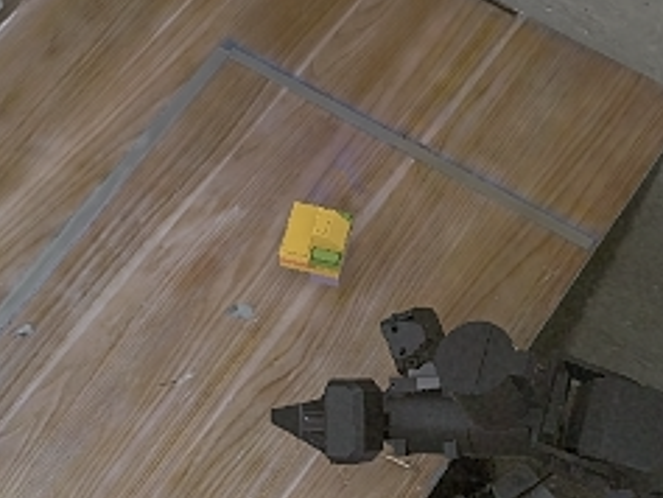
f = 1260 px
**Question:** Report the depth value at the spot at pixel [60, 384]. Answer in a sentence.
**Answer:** I'd estimate 1.30m.

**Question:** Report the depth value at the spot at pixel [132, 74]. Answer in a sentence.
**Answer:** I'd estimate 1.48m.

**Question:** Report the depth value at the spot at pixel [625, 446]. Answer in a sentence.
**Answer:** I'd estimate 0.89m.

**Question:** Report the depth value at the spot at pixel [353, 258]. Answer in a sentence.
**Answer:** I'd estimate 1.37m.

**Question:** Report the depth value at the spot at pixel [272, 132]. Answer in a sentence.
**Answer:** I'd estimate 1.44m.

